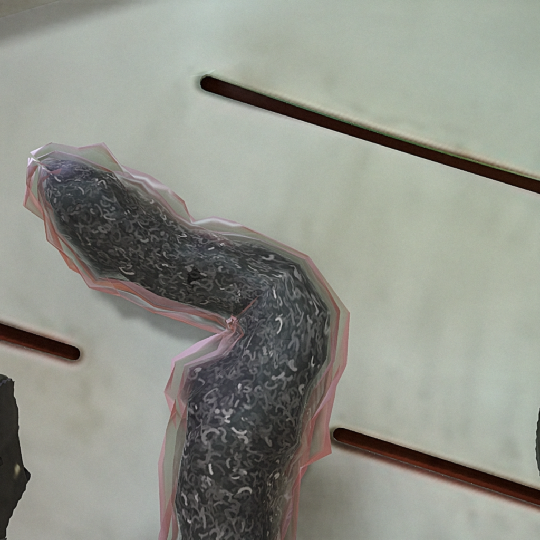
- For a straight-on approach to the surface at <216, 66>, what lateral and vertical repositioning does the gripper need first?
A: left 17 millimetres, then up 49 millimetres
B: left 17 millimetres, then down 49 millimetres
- A
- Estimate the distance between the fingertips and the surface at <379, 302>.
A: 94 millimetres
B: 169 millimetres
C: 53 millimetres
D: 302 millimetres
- A
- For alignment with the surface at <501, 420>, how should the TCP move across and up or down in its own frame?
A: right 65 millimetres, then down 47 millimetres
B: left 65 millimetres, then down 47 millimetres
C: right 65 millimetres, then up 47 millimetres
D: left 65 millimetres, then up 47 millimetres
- A
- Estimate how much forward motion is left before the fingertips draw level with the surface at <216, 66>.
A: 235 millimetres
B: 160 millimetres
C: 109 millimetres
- C
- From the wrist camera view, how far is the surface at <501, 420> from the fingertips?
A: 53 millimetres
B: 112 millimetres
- B
